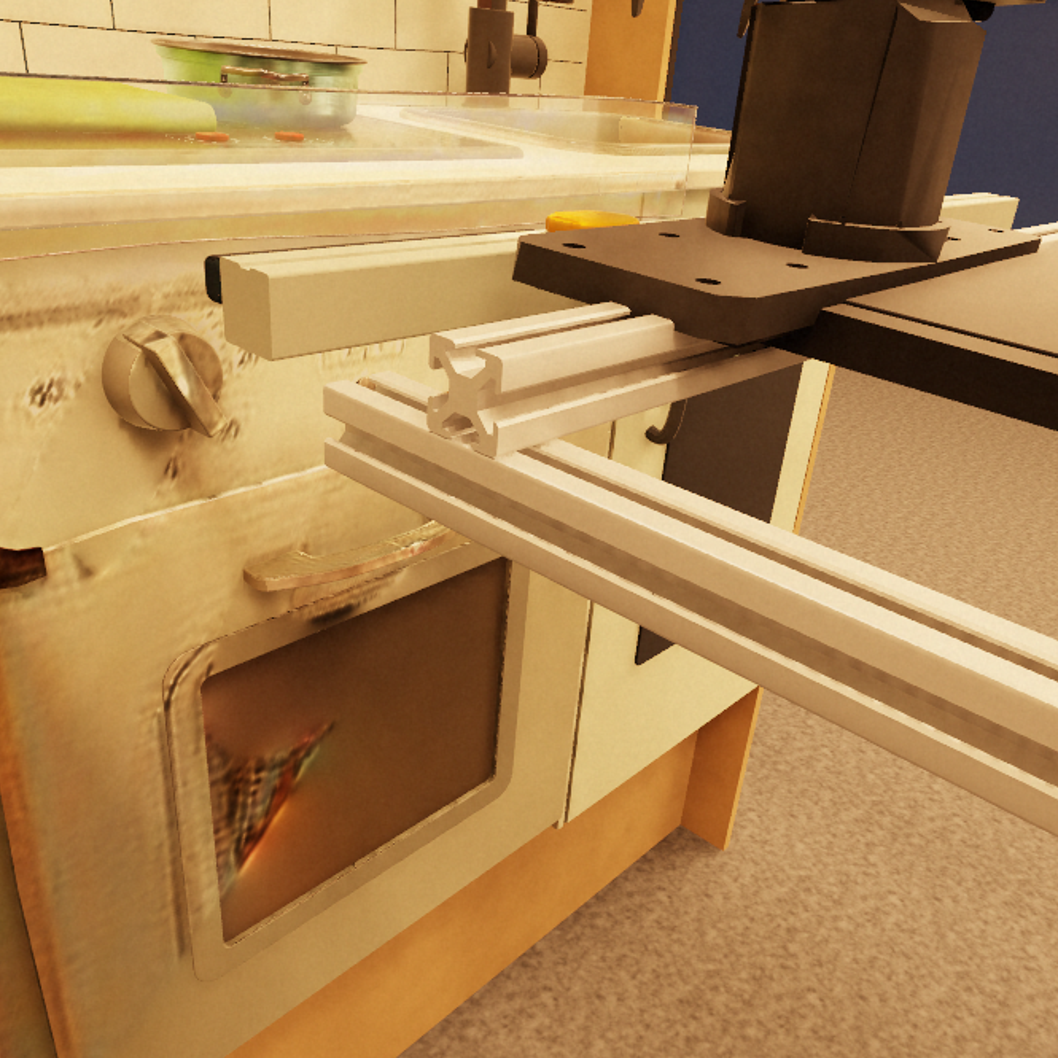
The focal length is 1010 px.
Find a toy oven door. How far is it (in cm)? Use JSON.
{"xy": [209, 705], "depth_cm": 43.0}
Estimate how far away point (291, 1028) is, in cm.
65.3
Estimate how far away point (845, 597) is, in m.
0.160
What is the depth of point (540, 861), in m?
0.828
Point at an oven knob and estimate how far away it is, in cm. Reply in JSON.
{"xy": [143, 377], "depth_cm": 33.8}
